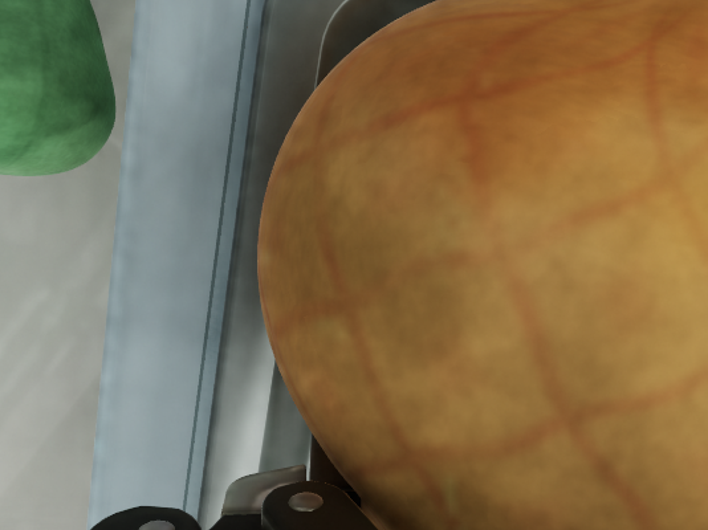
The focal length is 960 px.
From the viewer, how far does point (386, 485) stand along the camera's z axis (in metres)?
0.114

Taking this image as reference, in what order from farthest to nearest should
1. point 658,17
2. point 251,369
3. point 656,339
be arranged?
point 251,369 → point 658,17 → point 656,339

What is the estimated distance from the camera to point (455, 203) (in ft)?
0.341

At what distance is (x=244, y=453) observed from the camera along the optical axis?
179 mm

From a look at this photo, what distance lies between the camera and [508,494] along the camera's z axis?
0.104 m

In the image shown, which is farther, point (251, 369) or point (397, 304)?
point (251, 369)

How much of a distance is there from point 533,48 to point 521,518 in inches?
2.16

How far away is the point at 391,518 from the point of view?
12.0 cm

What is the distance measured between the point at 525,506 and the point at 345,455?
2.5cm

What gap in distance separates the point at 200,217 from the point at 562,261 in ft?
0.280

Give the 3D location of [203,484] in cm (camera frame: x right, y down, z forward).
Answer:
(-2.8, 4.2, 18.1)

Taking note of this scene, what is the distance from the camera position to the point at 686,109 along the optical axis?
0.108m

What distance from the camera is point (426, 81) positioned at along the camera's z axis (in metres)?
0.114

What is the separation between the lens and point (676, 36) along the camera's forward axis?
0.118 metres

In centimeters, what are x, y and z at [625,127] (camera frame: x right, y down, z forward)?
(3.0, -1.5, 10.5)

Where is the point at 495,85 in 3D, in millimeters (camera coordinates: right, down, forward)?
(16, -21, 110)

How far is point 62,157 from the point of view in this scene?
28.9 centimetres

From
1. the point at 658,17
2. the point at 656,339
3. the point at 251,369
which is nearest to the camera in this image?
the point at 656,339

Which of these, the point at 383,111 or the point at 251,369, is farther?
the point at 251,369

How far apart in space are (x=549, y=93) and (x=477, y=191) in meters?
0.015

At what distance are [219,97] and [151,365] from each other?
0.051m

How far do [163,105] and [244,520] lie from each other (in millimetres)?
73

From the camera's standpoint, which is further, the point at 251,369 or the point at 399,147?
the point at 251,369
